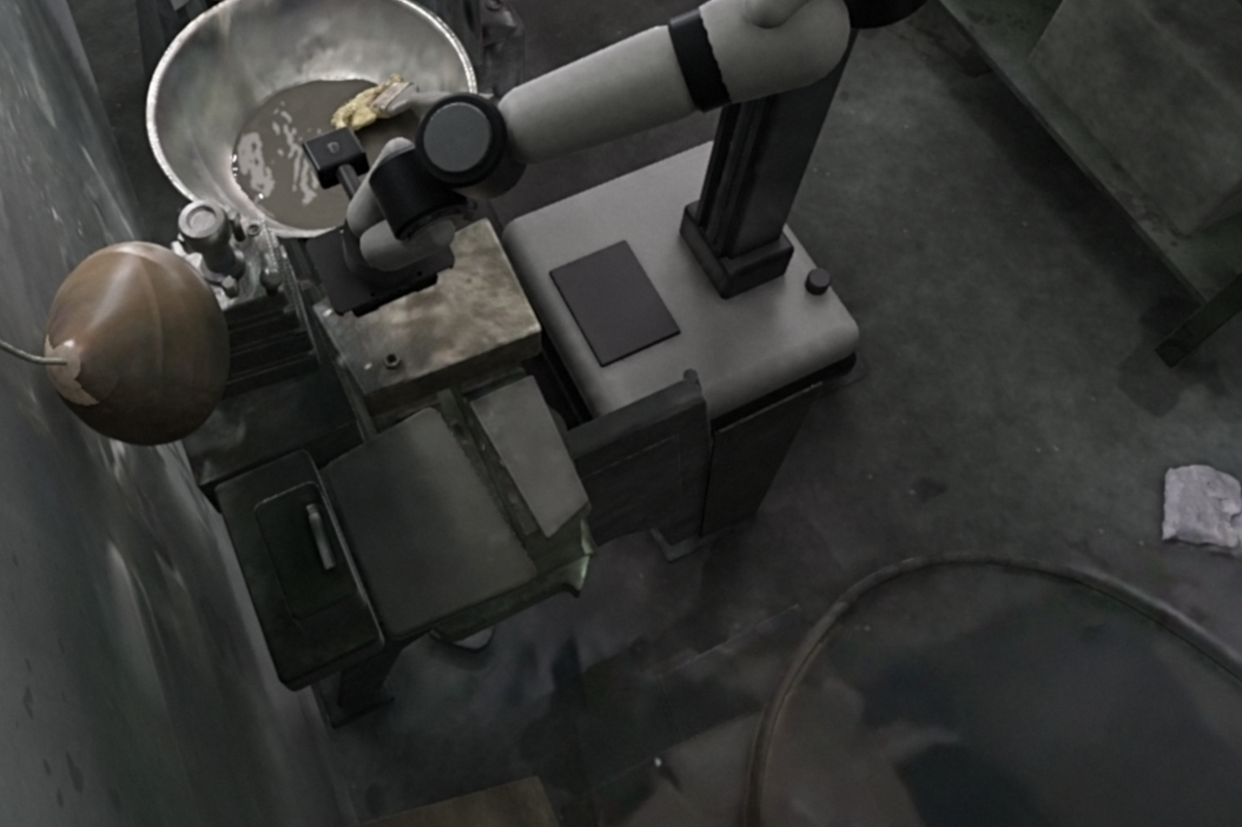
**Question:** What's the depth to the light grey scrap at 1204,521 (centimetres)?
**Answer:** 183.4

**Question:** Does the dark rectangular block at 389,513 have a width larger than 7 cm? (Y/N)
**Answer:** Y

**Question:** which one closer to camera, the dark rectangular block at 389,513 or the brown lamp shade at 150,302?
**Answer:** brown lamp shade

**Question:** Looking at the brown lamp shade at 150,302, how wide is it (centimetres)?
**Answer:** 14.2

**Question:** Next: overall length of the dark rectangular block at 389,513. I need it in centimetres.
**Answer:** 17.5

**Question:** Estimate the real-world distance between the light grey scrap at 1204,521 and the brown lamp shade at 150,302. I need it in centimetres.
**Answer:** 179.3

